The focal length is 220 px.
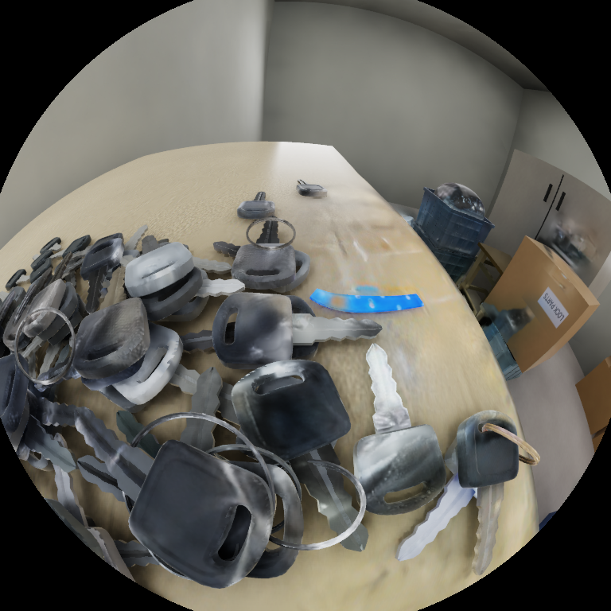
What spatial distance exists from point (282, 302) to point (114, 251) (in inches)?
3.44

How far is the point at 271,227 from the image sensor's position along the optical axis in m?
0.11

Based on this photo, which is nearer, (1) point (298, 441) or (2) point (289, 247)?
(1) point (298, 441)

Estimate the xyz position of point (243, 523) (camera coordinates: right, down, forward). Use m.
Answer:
(-0.011, 0.039, 0.026)

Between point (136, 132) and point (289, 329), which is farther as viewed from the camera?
point (136, 132)

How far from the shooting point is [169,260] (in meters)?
0.07

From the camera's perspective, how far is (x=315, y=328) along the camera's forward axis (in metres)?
0.07

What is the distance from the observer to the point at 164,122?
1.984 feet

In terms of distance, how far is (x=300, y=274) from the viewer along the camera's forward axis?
0.09 metres

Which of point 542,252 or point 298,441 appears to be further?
point 542,252

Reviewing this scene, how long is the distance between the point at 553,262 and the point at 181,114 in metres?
1.90

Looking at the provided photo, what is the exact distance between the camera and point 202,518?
2.2 cm

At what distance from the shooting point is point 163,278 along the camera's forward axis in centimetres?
5.9

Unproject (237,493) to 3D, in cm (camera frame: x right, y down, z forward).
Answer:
(-1.1, 3.0, 2.6)

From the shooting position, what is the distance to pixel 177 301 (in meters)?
0.06

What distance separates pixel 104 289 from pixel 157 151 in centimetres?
101.6

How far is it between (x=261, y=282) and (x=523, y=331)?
1.31m
